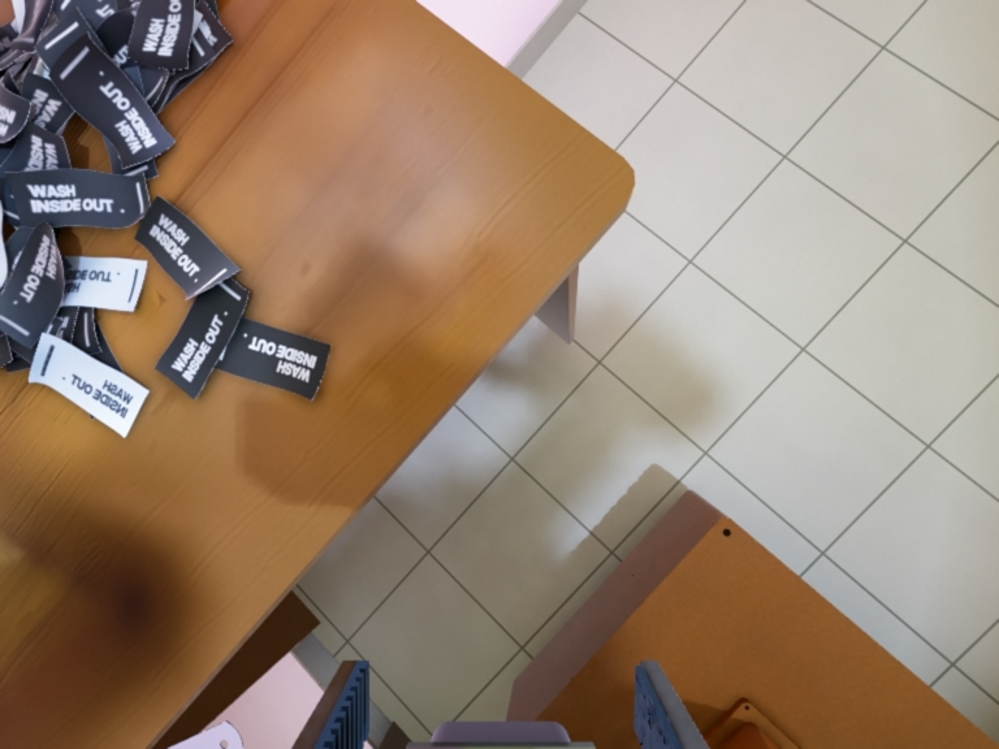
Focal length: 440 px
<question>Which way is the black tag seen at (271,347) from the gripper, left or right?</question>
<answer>The answer is left.</answer>
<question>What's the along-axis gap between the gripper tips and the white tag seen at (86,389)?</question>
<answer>Roughly 17.3 cm.</answer>
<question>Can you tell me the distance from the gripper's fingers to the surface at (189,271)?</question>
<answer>Around 33.3 cm, I'd say.</answer>
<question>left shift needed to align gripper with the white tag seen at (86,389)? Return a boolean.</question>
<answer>true</answer>
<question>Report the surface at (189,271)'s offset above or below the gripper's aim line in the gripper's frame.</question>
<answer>For the arm to point straight at the surface at (189,271), its up/down shift in the gripper's frame is 18.2 cm up.</answer>
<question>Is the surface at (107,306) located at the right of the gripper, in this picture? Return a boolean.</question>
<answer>false</answer>
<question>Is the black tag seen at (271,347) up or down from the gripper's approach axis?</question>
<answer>Shift up.</answer>
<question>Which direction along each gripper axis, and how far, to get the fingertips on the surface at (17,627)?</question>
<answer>Move the gripper 35.9 cm to the left, 8.1 cm down and 17.8 cm forward.</answer>
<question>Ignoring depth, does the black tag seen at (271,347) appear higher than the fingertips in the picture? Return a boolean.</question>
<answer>True.</answer>
